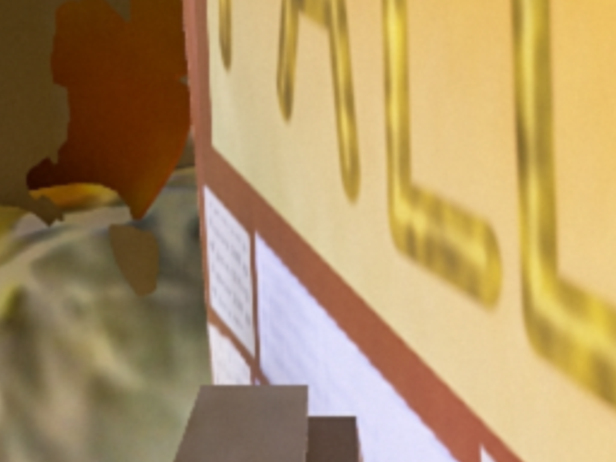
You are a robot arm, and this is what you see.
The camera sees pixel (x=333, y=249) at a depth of 0.21 m.
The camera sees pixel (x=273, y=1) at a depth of 0.22 m.
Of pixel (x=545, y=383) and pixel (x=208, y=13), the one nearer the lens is pixel (x=545, y=383).
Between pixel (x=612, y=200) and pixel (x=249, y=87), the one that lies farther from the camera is pixel (x=249, y=87).
